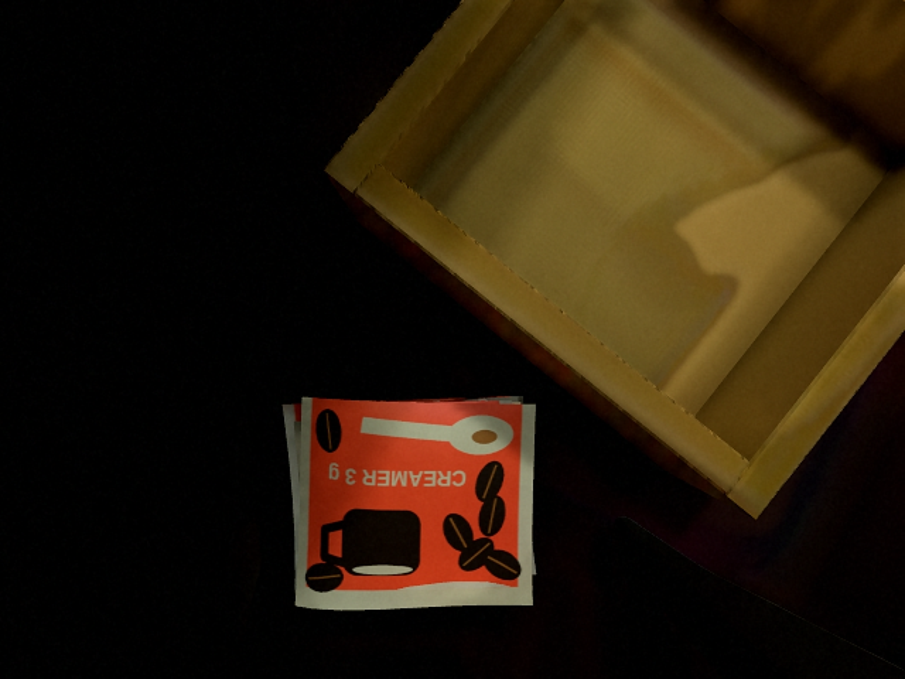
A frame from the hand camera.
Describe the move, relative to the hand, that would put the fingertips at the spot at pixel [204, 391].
To get to the spot at pixel [204, 391]: 7.2 cm to the left, 2.1 cm up and 4.1 cm forward.

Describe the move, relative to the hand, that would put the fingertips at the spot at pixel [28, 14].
To get to the spot at pixel [28, 14]: 12.7 cm to the left, 12.8 cm up and 8.5 cm forward.

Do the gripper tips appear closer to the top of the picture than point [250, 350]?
No.

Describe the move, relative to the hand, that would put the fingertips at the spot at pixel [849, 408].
To get to the spot at pixel [849, 408]: 12.7 cm to the right, 1.5 cm up and 4.1 cm forward.

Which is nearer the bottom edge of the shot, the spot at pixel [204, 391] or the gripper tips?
The gripper tips are closer to the bottom edge than the spot at pixel [204, 391].

